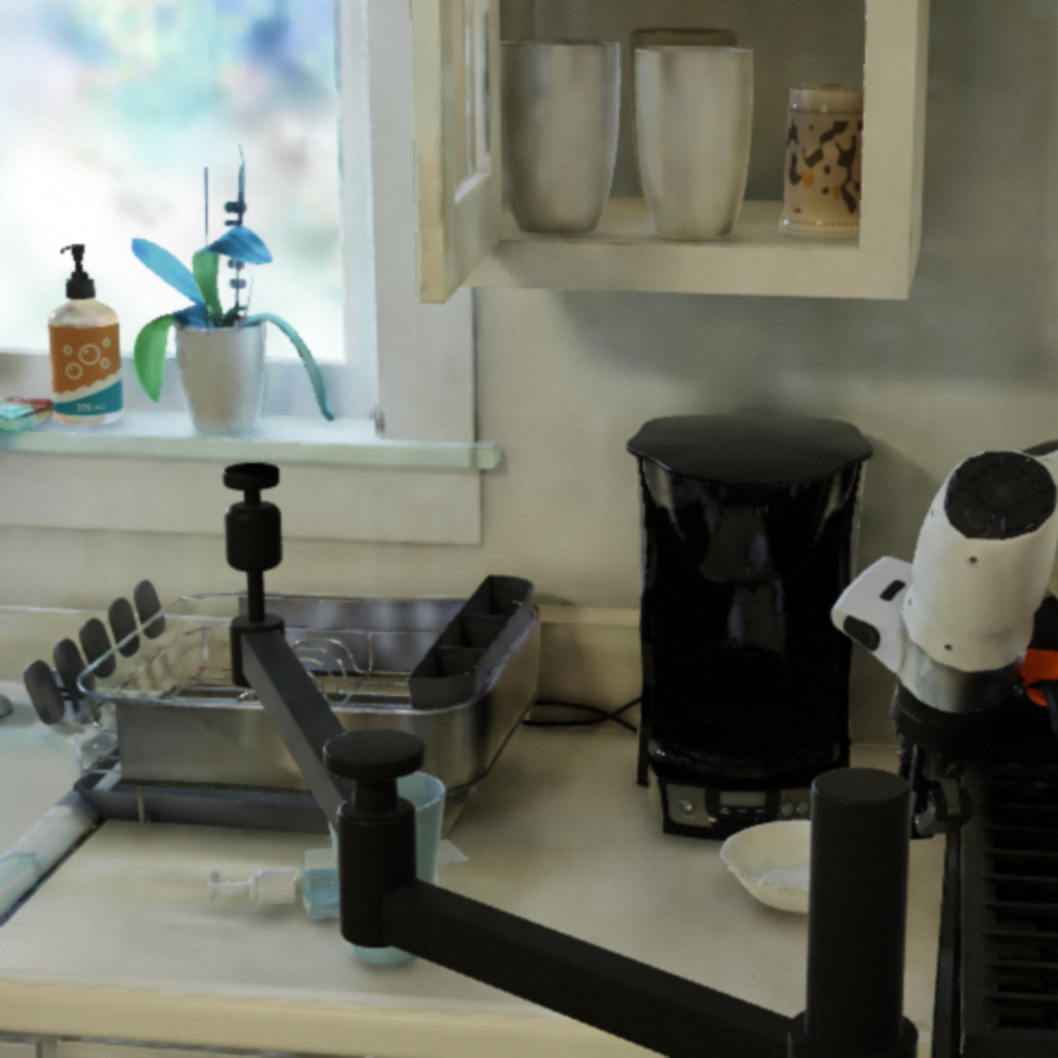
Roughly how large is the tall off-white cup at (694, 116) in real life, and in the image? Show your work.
Physical size ≈ 15.1 cm
Endpoints: (694, 46), (694, 238)
Size in pixels = 238 - 46 = 192 px
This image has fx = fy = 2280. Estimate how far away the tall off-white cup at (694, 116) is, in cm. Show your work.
Distance from the camera = focal length × physical size / size in pixels = 2280 × 15.1 / 192 = 179.3 cm
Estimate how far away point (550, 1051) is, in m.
1.623
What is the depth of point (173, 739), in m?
1.902
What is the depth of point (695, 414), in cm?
216.1
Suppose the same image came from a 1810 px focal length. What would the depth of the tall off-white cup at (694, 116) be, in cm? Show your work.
Distance from the camera = focal length × physical size / size in pixels = 1810 × 15.1 / 192 = 142.3 cm
